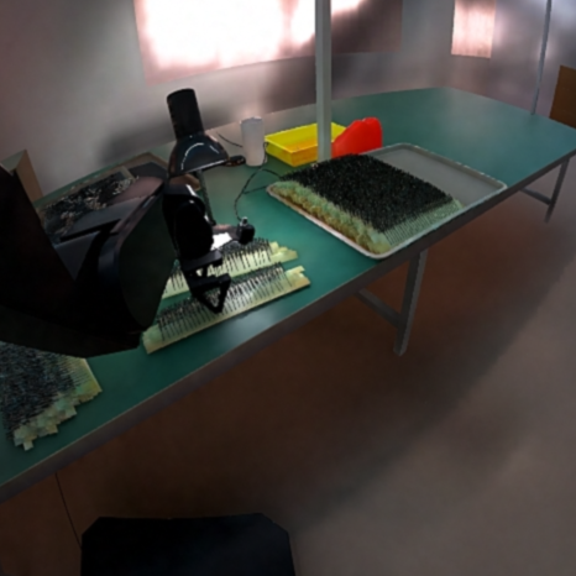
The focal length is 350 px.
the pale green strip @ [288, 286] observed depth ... 26 inches.
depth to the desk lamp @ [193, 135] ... 22 inches.
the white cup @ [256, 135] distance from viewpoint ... 42 inches.
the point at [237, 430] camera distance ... 48 inches.
